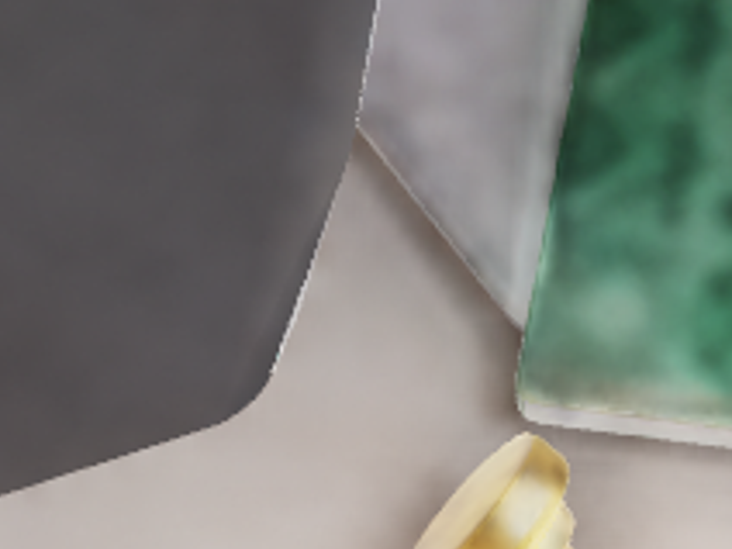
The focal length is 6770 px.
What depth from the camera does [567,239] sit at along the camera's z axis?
0.584m

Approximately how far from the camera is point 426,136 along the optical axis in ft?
1.943

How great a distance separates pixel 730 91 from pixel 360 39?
297 millimetres

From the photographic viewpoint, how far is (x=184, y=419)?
12.05 inches

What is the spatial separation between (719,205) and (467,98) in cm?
2.6

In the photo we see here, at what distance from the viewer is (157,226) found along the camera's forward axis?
0.963 feet

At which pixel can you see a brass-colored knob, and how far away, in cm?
(505,530), 56.1 cm

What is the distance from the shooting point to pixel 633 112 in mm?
588

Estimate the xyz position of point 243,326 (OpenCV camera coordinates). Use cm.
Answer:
(-0.5, 0.2, 30.3)

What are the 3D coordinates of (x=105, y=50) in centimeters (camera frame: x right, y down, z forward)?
(-1.1, -0.9, 28.2)

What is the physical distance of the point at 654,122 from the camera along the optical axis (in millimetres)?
587

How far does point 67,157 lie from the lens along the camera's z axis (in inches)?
11.27

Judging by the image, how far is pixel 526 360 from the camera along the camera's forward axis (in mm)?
580
